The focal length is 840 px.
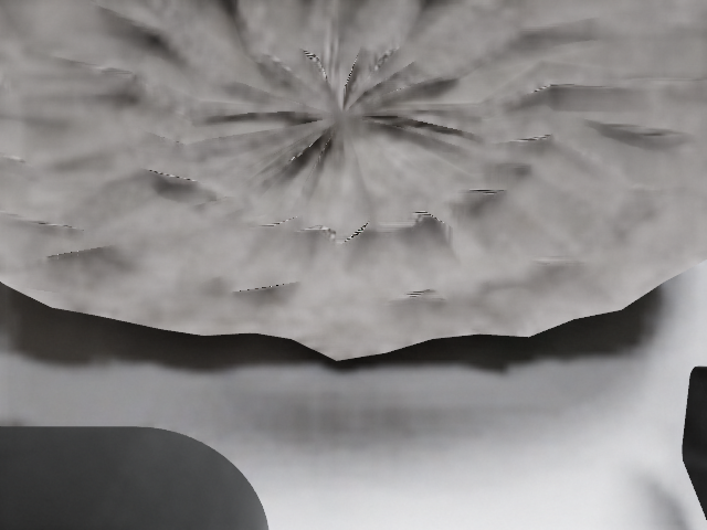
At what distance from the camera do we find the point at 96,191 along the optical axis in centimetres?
10.5

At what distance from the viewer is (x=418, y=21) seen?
0.09 meters

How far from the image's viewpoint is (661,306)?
15.1cm

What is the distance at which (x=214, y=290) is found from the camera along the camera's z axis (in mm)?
124

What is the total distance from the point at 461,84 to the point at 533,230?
2.6 centimetres

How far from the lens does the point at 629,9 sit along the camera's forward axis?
8.6cm

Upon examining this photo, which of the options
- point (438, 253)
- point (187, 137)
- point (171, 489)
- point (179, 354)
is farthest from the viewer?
point (179, 354)

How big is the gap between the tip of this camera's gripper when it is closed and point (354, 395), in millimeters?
18

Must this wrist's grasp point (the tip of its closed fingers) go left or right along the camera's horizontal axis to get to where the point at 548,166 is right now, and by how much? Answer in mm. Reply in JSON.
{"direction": "right", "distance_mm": 27}

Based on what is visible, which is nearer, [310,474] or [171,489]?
[171,489]

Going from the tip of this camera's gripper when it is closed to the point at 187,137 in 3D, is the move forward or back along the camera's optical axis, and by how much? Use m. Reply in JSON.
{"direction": "back", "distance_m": 0.023}

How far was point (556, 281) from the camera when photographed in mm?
121

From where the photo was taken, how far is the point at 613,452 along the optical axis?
0.428 ft

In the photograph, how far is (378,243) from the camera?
11.7cm

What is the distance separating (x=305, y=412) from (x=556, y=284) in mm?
44

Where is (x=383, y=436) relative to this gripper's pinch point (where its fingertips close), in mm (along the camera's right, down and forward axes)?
(7, 6, 13)

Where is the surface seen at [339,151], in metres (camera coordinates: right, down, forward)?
(-0.002, -0.014, 0.105)

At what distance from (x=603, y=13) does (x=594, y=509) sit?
0.07m

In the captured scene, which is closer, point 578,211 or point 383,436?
point 578,211

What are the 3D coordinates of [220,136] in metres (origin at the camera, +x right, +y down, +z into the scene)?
(-0.015, -0.015, 0.097)

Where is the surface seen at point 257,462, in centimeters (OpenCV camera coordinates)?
(-1.5, 3.0, 12.9)

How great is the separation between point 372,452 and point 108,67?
0.231 feet

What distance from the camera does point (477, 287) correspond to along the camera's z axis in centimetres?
12.3

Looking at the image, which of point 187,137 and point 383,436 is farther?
point 383,436

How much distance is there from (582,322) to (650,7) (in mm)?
73

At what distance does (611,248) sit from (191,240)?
0.06 m

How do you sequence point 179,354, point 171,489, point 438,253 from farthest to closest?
point 179,354, point 438,253, point 171,489
